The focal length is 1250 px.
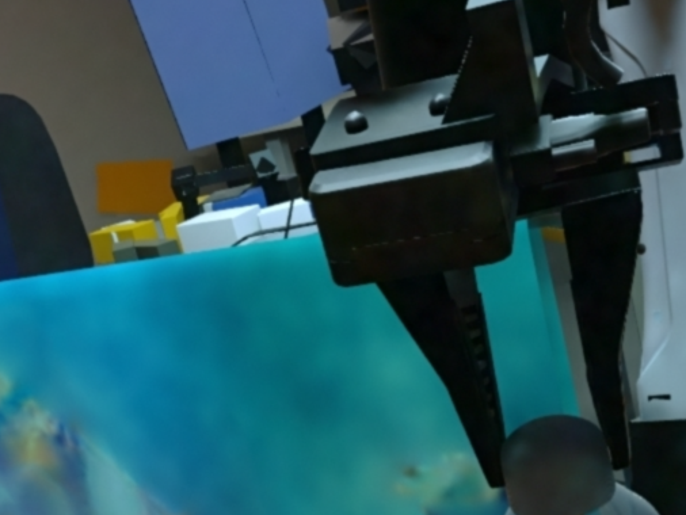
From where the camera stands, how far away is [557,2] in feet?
1.112

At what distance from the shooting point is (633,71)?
556mm

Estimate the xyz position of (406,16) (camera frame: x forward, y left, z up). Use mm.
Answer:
(338, -17, 64)

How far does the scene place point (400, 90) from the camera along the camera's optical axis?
0.302 m

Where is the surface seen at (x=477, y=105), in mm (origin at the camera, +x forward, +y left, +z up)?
(266, -28, 32)

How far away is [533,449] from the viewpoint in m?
0.342

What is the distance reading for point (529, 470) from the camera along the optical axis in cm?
34.0

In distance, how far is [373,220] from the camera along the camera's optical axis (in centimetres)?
26.8

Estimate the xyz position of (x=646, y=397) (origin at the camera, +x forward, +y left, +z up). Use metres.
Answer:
(0.554, -0.136, -0.063)

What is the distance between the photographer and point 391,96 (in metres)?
0.299

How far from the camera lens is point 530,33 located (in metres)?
0.332

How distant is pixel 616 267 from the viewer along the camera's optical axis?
321mm
